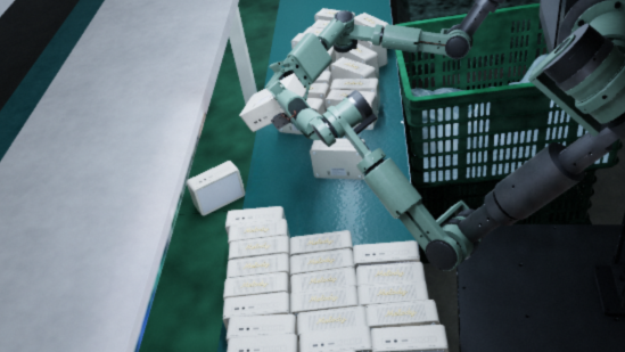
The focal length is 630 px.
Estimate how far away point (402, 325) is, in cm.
122.5
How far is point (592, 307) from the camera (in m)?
1.716
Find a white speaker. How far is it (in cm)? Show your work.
Position in the image: (222, 177)
Opposite edges: (192, 199), (240, 176)
Size in pixels = √((240 - 192)² + (199 - 176)²) = 53 px
Real size ≈ 14.6 cm
Depth = focal length × real size / size in pixels = 630 × 14.6 / 53 = 173.5 cm
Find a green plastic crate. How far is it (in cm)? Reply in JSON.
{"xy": [520, 113], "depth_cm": 183.6}
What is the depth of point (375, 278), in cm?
131.6
